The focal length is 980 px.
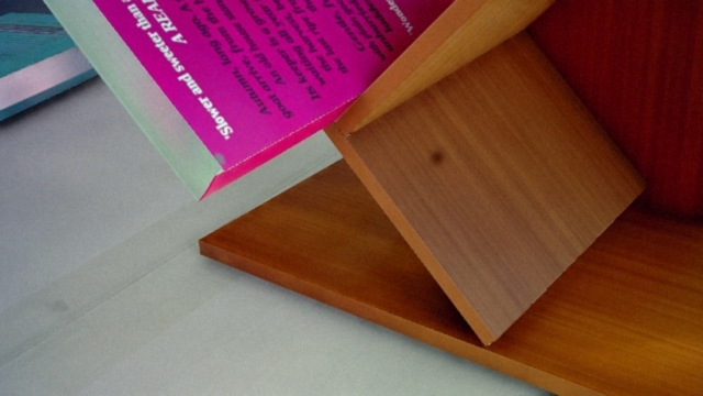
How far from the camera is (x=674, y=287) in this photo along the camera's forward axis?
1.607ft

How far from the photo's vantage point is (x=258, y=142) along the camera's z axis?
39.0cm

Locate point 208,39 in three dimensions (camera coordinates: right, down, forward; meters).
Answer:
(-0.059, -0.065, 0.401)

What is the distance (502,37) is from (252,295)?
0.195 metres

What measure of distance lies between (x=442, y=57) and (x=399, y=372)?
0.148 metres

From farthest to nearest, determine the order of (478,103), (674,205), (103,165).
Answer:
(103,165)
(674,205)
(478,103)

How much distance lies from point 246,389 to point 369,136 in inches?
5.17

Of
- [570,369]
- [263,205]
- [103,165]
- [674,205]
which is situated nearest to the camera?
[570,369]

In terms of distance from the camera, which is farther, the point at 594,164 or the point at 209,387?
the point at 594,164

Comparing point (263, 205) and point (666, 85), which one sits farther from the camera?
point (263, 205)

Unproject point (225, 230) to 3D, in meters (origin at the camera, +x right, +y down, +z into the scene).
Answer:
(-0.073, 0.019, 0.568)

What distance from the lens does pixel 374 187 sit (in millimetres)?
454

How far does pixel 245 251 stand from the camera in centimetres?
54.5

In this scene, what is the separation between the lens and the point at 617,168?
0.552m

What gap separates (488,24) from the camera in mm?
440

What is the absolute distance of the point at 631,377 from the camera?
42.8cm

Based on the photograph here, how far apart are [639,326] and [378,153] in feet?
0.486

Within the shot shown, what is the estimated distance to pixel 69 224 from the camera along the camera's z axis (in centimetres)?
61.2

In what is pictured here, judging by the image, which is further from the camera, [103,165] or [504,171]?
[103,165]

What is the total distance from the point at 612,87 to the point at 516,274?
0.142m

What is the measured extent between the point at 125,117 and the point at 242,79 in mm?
401

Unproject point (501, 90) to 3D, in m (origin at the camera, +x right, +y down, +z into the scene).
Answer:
(0.081, -0.058, 0.530)

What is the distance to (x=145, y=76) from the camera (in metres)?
0.380
